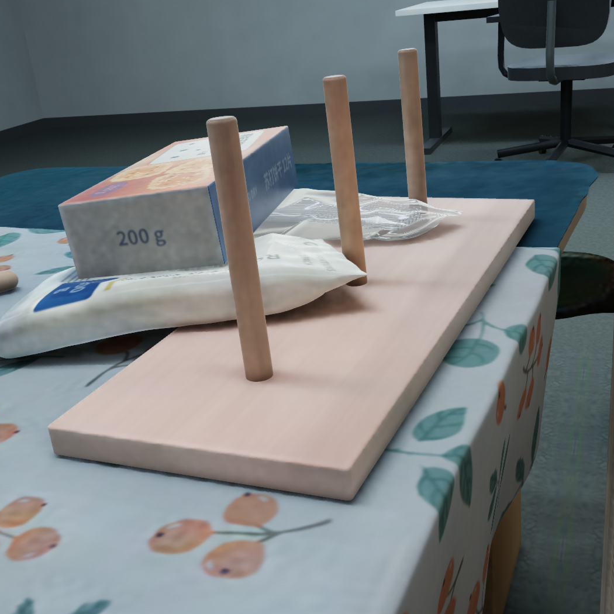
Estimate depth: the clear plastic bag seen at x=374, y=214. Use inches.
22.9
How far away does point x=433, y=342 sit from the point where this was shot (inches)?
16.7
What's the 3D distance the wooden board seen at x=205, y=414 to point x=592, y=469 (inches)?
55.5
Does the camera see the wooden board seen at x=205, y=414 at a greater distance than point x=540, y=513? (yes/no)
no
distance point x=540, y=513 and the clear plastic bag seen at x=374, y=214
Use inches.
43.2
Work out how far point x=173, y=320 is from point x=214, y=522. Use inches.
6.6
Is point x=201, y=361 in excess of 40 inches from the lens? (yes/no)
no
